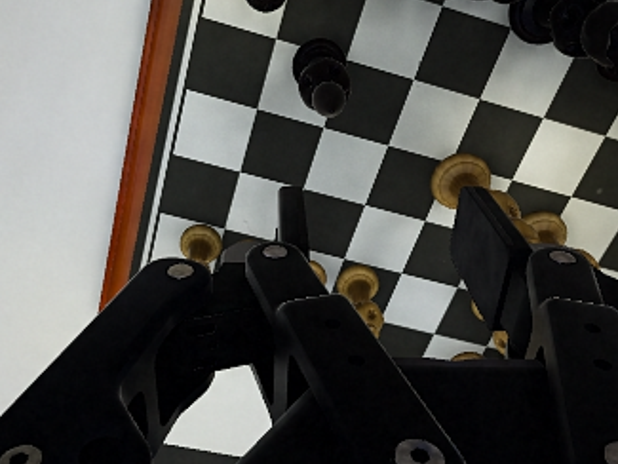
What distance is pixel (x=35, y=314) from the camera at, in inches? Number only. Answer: 16.2
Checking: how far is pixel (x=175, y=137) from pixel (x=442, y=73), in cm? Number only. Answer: 15.4
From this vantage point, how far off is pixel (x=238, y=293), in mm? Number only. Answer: 117
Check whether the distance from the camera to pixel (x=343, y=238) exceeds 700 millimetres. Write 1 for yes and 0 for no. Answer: 0
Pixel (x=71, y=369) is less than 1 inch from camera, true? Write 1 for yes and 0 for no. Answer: 0
